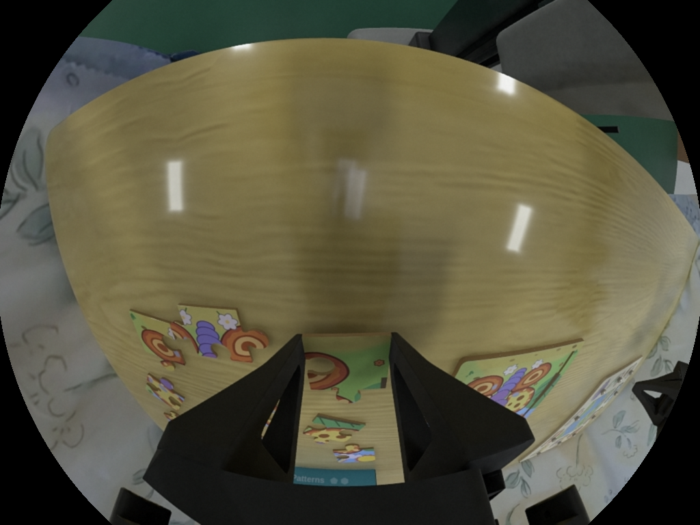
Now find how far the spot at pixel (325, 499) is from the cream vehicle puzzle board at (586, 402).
487mm.
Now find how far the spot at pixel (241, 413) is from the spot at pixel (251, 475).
18mm.
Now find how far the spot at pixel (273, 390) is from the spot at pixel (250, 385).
7mm.
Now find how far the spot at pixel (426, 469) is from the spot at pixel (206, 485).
58mm.
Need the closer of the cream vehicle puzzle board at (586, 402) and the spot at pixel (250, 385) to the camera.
The spot at pixel (250, 385).
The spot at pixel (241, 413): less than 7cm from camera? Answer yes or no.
Yes.
